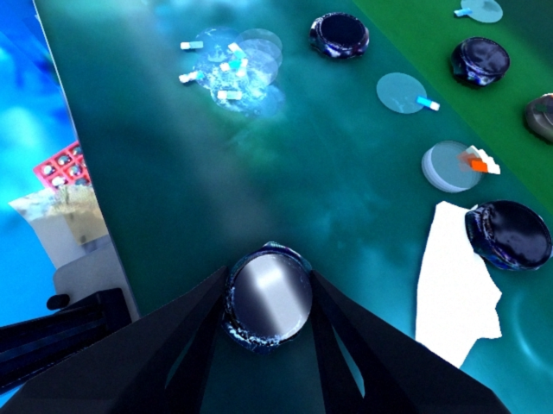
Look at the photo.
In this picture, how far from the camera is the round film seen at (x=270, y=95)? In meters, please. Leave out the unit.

0.160

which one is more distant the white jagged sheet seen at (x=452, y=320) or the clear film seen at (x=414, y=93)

clear film

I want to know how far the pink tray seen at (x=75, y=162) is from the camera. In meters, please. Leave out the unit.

0.877

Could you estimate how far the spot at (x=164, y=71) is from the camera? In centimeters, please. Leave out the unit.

16.7

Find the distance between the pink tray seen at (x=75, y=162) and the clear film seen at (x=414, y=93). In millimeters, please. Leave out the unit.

1249

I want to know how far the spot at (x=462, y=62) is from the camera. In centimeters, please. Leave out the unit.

17.1

